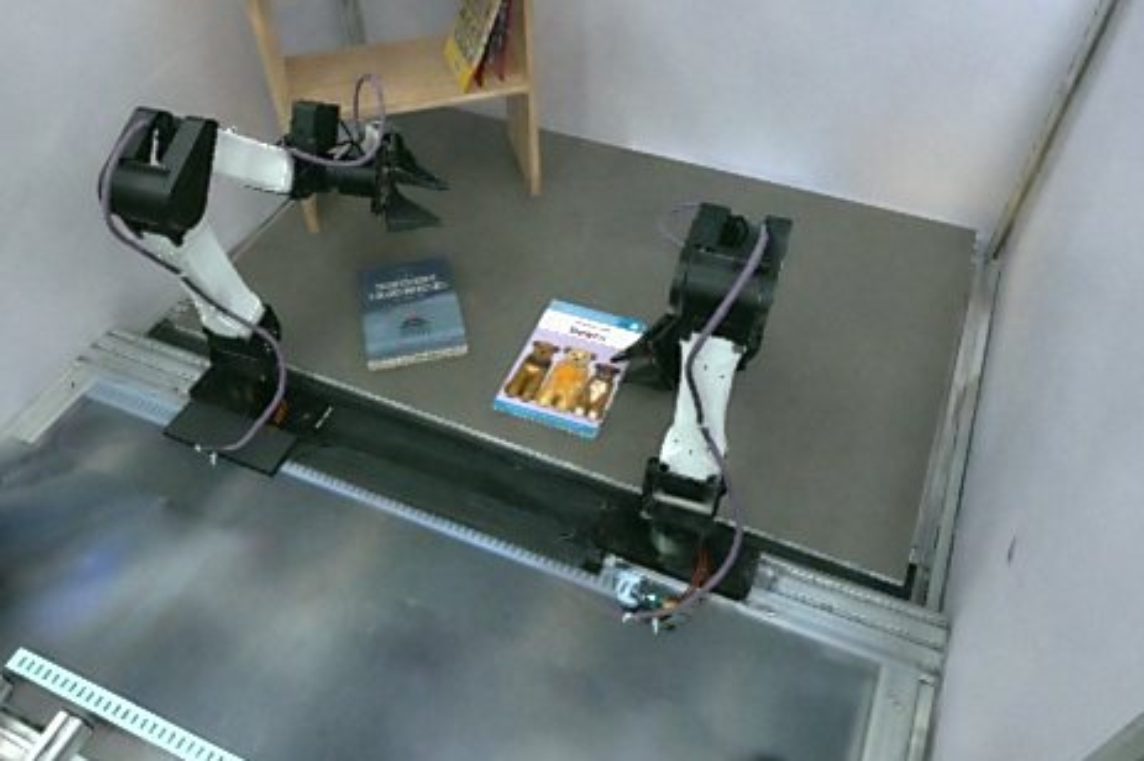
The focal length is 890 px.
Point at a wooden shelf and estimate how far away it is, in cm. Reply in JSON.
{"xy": [411, 60], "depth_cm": 146.7}
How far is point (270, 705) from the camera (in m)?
0.980
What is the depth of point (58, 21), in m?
1.148
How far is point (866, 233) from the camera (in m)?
1.472
